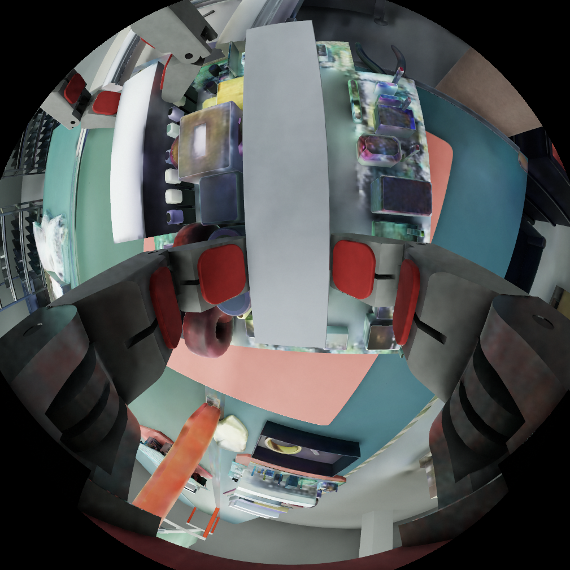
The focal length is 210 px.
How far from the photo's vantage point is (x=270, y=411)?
1.138 ft

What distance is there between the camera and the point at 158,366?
60 mm

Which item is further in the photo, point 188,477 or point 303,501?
point 303,501

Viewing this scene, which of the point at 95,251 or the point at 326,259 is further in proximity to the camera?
the point at 95,251

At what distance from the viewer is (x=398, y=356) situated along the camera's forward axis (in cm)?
25.8

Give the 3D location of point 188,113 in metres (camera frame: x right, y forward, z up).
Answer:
(-0.099, 0.147, 0.176)

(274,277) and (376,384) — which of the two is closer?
(274,277)

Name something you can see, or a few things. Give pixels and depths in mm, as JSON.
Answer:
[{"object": "black tray", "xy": [329, 450], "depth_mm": 311}, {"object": "white plastic bag", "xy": [49, 256], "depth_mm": 357}, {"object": "orange strip", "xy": [191, 431], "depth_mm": 298}]

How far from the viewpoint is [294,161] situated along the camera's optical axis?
4.04 inches

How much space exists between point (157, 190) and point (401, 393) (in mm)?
417

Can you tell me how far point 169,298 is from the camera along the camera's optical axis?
0.239 ft

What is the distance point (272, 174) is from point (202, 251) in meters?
0.057

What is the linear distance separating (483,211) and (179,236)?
343 mm

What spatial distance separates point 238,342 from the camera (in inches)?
9.05

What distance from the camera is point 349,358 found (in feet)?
0.859

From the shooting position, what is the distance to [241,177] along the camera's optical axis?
12.7cm

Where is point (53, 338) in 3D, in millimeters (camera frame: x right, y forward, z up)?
(-40, 19, -9)

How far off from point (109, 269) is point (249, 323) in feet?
0.505
